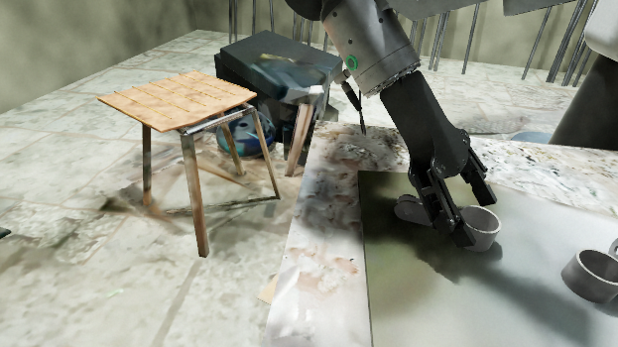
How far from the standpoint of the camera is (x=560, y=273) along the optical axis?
0.282 metres

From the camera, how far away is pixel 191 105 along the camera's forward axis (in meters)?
1.208

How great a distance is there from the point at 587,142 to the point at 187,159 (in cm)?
105.5

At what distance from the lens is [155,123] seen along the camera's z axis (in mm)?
1086

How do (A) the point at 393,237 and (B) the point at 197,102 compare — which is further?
(B) the point at 197,102

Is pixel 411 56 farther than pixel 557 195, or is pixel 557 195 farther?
pixel 557 195

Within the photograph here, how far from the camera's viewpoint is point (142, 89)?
4.270ft

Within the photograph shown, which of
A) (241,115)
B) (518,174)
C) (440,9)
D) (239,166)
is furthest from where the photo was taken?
(239,166)

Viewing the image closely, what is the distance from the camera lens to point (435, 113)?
28.6 centimetres

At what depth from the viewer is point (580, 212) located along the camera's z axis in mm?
349

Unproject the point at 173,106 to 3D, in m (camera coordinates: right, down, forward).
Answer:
(-0.502, -0.247, 1.194)

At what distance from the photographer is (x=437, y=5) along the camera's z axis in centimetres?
23.2

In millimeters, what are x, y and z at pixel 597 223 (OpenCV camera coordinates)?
(302, 53, 336)

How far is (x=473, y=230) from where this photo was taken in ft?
0.937

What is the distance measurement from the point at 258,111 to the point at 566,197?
172.8 cm

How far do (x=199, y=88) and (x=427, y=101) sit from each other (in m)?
1.226

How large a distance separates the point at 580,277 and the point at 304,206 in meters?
0.247
